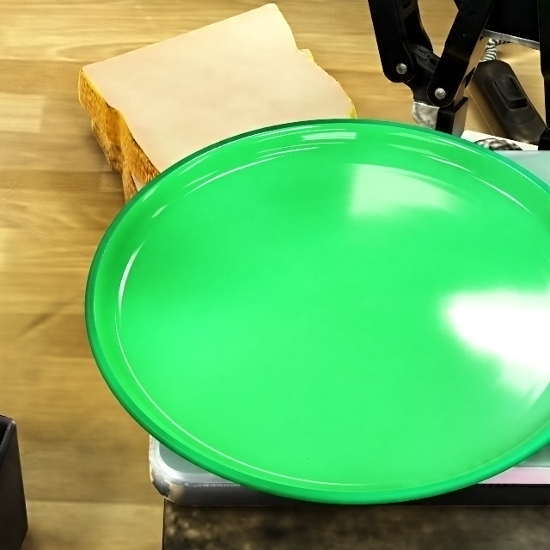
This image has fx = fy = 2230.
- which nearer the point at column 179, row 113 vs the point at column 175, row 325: point at column 175, row 325
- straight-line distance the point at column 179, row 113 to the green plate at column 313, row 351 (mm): 319
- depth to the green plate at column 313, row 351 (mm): 742
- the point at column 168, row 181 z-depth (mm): 796
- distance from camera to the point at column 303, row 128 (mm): 815
